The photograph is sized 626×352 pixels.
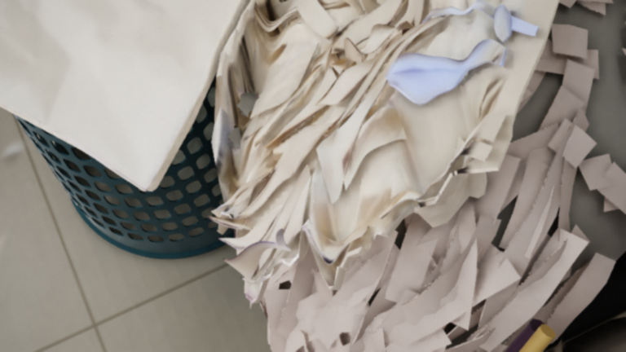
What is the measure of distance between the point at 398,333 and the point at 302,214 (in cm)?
15.8

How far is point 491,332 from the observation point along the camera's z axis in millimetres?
672

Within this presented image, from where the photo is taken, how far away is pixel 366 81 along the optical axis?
25.32 inches

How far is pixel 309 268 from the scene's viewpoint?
707 mm

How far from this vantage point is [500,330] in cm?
67.3

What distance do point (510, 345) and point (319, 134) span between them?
0.24 m

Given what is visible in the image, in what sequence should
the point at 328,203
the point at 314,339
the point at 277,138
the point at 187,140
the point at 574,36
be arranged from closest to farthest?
the point at 328,203, the point at 574,36, the point at 314,339, the point at 277,138, the point at 187,140

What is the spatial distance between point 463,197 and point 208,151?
22.06 inches

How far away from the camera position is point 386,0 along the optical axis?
835 mm

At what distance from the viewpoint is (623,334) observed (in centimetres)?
83.6

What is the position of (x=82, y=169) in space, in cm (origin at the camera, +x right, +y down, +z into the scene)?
(-32.7, -0.9, 103.8)

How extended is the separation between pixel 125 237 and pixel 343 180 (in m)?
0.84

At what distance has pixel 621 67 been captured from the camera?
0.68m

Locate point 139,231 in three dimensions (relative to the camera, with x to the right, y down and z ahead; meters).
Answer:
(-0.304, 0.098, 1.285)

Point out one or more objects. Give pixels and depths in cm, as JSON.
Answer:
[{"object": "teal plastic laundry basket", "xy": [58, 152], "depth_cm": 100.3}, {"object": "cream strips", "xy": [314, 133], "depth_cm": 66.6}]

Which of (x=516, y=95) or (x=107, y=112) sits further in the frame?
(x=107, y=112)

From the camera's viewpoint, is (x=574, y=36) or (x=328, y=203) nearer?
(x=328, y=203)

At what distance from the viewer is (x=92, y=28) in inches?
33.72
